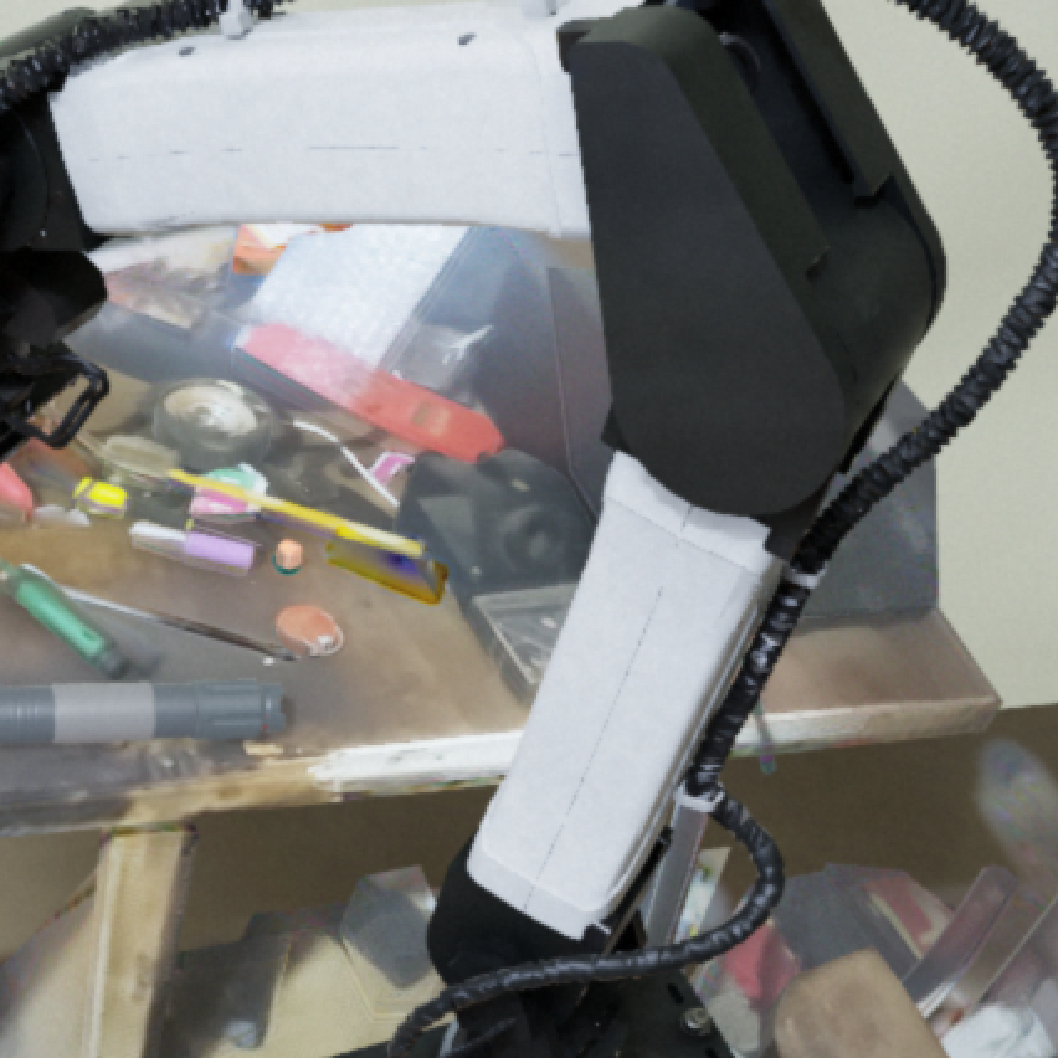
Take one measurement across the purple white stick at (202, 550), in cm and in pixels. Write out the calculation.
Actual size ≈ 6.6 cm
Endpoints: (131, 533), (251, 563)
Size in pixels = √((251 - 131)² + (563 - 533)²) = 124 px
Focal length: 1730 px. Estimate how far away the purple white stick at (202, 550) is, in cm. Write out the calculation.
Depth = focal length · actual size / size in pixels = 1730 · 6.6 / 124 = 92.1 cm
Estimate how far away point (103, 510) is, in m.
0.943
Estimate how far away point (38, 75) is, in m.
0.493
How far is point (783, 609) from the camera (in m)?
0.518
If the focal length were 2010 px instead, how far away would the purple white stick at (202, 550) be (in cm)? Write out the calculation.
Depth = focal length · actual size / size in pixels = 2010 · 6.6 / 124 = 107.0 cm
